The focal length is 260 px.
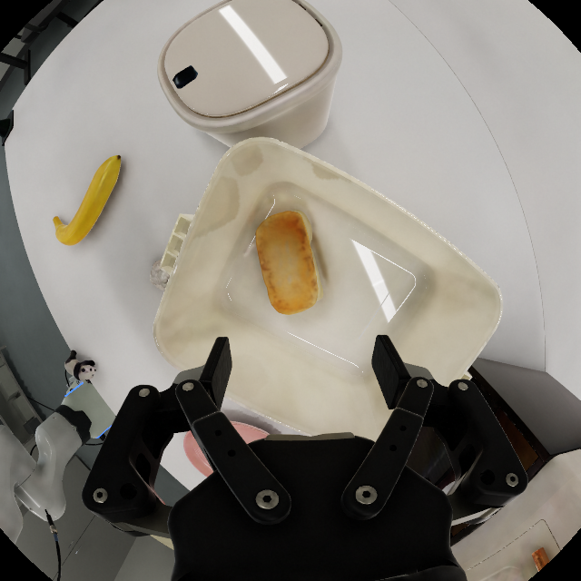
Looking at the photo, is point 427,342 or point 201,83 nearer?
point 201,83

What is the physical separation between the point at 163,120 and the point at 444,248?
0.357m

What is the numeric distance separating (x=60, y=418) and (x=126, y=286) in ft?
1.476

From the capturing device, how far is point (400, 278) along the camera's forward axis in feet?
0.938

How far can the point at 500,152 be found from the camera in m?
0.233

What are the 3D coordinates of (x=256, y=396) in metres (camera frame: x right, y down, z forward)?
(-0.030, 0.093, 0.212)

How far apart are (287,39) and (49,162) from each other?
48.1 centimetres

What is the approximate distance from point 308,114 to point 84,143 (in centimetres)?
37.6

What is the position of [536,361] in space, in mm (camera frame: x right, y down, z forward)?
(440, 127, 299)

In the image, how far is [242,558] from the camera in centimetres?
3.8

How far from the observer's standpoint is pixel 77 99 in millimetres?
255

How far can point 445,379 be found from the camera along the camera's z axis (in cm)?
18.9

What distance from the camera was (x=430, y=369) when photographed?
214 mm

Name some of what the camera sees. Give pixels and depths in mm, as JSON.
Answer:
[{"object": "yellow banana", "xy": [110, 178], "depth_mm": 266}]

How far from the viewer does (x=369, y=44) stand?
0.216m

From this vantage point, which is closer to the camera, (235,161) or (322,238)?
(235,161)

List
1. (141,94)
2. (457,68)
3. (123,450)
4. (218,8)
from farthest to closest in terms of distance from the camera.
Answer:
(141,94)
(457,68)
(218,8)
(123,450)

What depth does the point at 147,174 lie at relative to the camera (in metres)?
0.285
